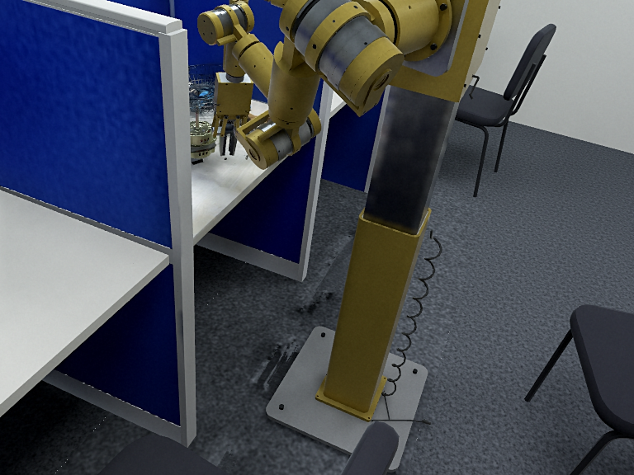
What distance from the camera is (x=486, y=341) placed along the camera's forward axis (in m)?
2.104

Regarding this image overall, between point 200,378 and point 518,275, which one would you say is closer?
point 200,378

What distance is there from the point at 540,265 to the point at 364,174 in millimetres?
998

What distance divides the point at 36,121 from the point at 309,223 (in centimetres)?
113.2

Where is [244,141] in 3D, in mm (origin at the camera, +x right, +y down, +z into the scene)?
(-139, -185, 1022)

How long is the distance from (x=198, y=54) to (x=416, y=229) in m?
1.074

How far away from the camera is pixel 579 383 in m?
1.989

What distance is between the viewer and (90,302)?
1.005m

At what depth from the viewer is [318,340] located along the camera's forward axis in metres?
1.955

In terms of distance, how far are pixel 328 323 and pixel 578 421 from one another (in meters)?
0.943

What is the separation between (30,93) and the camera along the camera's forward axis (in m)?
1.075

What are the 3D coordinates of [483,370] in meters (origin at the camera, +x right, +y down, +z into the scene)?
(0.619, 0.496, 1.979)

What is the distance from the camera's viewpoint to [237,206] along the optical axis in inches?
85.48

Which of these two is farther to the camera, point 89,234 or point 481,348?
point 481,348

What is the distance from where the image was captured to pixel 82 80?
1.003 m

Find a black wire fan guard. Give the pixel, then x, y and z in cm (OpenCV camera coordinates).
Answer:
[191, 95], at (-41.4, -47.2, 176.1)

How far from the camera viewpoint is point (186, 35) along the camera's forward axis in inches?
36.04

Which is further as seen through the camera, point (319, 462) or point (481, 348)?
point (481, 348)
